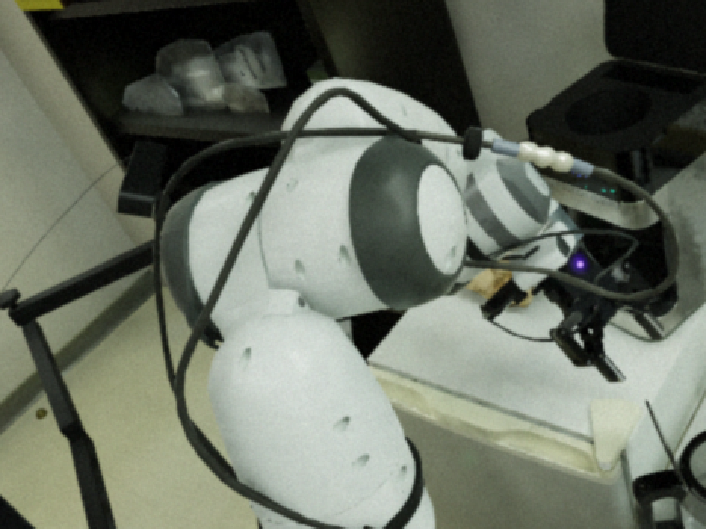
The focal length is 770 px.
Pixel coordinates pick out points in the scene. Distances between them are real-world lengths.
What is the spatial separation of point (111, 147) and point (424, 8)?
0.937 meters

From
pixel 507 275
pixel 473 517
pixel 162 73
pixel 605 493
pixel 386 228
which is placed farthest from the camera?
pixel 162 73

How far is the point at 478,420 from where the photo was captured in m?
1.194

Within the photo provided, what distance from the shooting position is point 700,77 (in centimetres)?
106.0

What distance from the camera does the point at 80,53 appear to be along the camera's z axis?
1849mm

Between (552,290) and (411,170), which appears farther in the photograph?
(552,290)

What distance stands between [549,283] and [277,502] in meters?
0.562

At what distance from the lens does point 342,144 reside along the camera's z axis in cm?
53.8

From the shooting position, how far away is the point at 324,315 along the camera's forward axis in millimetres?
501

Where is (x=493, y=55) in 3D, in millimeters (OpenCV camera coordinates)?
(262, -390, 1440)

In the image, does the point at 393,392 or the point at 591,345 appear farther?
the point at 393,392

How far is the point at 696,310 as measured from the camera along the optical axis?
120.7 centimetres

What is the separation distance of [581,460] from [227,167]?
56.30 inches

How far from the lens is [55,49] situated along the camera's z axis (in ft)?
5.823

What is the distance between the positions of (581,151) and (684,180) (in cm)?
15.1

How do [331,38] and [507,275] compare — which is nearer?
[331,38]

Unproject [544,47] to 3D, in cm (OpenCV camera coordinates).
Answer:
(33.8, -38.1, 135.9)

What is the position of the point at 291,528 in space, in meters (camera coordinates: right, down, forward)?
(-0.038, 0.160, 0.471)

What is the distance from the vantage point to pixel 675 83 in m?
1.096

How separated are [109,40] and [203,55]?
45.8 centimetres

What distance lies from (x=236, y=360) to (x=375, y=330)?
1.955 metres

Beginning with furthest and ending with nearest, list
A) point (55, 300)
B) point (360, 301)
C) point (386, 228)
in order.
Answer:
point (55, 300) > point (360, 301) > point (386, 228)

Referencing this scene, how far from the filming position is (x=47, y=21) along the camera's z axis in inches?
70.01
